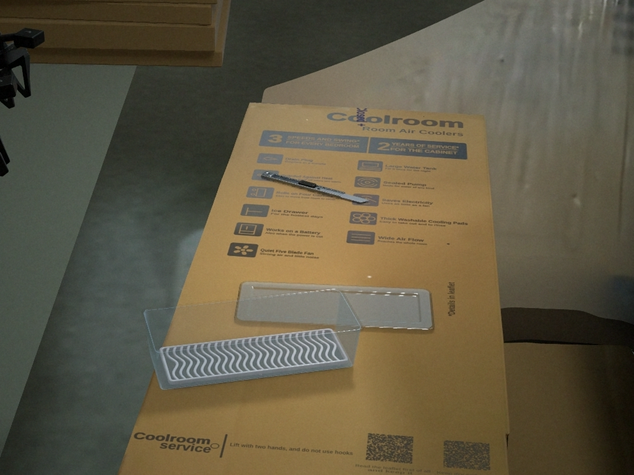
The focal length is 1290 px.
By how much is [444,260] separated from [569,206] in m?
1.319

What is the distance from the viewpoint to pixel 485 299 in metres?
1.944

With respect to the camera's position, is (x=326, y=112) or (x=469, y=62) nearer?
(x=326, y=112)

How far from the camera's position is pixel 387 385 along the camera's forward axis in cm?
173.1

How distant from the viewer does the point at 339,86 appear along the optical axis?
3.532 metres

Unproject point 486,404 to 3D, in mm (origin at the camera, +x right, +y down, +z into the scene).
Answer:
(222, 220, 1699)

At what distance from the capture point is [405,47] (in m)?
3.589

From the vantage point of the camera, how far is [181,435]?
5.301 ft

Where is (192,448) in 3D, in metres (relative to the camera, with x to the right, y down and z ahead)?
(-0.153, 0.260, 1.593)

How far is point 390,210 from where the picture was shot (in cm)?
219.7

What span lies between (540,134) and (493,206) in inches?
10.30

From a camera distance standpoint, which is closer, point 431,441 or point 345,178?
point 431,441

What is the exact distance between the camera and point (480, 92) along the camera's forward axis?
3494mm

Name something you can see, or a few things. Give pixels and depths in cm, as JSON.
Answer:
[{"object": "silver box cutter", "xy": [283, 179], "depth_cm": 228.9}, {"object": "plastic tray", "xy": [194, 373], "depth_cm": 170.0}]

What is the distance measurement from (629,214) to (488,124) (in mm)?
447

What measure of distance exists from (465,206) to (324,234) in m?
0.269

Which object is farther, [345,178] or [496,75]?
[496,75]

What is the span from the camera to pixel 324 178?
2.302 meters
